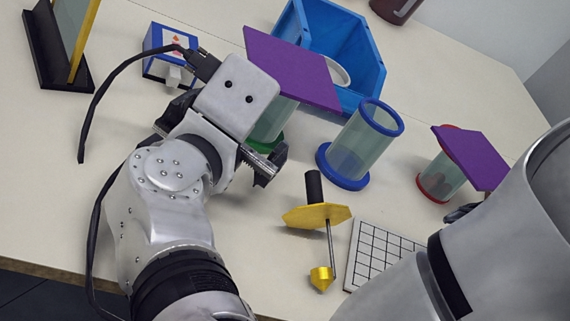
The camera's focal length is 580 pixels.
Query: Now find how far the cover located at (297, 70) is from the red-rimmed jar located at (442, 186). (Unit: inches) Tell me briefly.
Result: Estimated: 9.8 inches.
Query: what's the real distance point (525, 153) to the yellow octagonal utensil located at (315, 217)
(Unit: inches) Tell me briefly.
Result: 13.1 inches or so.
Query: How far into the scene is the cover located at (297, 70), counting from the camera? (Unit: inches) Tell me briefly.
Result: That's 23.0 inches.
Query: Camera distance of the yellow octagonal utensil located at (315, 217)? (Unit: inches) Tell me briefly.
Result: 21.2 inches, roughly.
Query: How far apart are point (288, 137) and point (376, 61) in real space, point to point? (Unit: inches) Tell me briefly.
Result: approx 6.7 inches
Query: Which is at a greater distance from the camera, the red-rimmed jar located at (442, 186) or point (535, 248)? Tell me briefly.
Result: The red-rimmed jar located at (442, 186).
